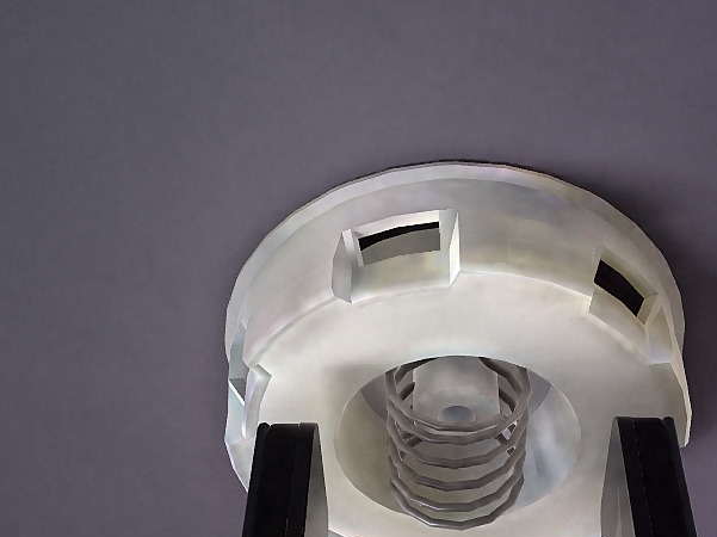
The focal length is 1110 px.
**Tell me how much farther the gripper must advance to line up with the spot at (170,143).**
About 2.6 cm.

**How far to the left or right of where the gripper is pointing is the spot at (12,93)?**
5.4 cm left, approximately.

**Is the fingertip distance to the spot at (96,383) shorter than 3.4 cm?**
Nope

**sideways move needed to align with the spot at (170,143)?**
3.7 cm left to line up with the spot at (170,143).

